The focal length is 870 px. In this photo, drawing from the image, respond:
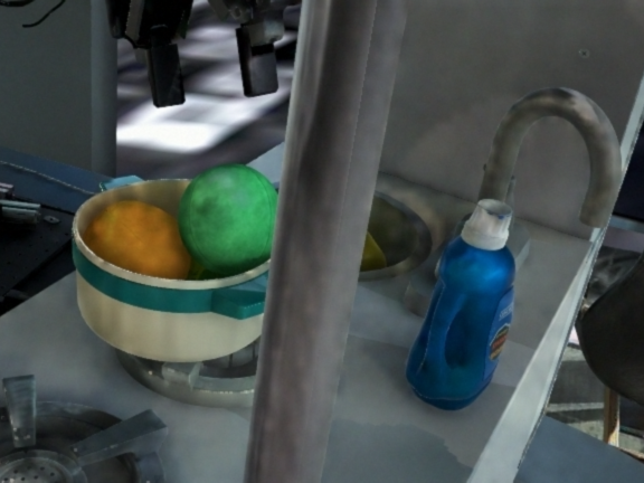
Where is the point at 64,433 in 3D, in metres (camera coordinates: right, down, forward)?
(-0.139, 0.104, 0.465)

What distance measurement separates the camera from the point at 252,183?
19.23 inches

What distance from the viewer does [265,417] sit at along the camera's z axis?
257mm

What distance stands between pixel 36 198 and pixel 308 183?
1201 millimetres

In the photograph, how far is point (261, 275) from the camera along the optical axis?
47.7 cm

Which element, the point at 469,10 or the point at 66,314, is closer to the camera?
the point at 66,314

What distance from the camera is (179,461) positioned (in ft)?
1.512

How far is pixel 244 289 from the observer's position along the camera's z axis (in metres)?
0.465

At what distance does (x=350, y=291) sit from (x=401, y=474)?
266mm

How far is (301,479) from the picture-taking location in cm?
26.7

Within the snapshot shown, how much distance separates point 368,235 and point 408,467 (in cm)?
25.4

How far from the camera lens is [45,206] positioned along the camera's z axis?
1.267 metres

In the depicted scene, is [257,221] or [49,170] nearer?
[257,221]

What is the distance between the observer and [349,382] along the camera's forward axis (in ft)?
1.761

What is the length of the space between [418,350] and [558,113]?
18.4 centimetres

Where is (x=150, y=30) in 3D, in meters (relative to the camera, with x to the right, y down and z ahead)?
(-0.104, -0.128, 0.524)

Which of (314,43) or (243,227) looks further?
(243,227)
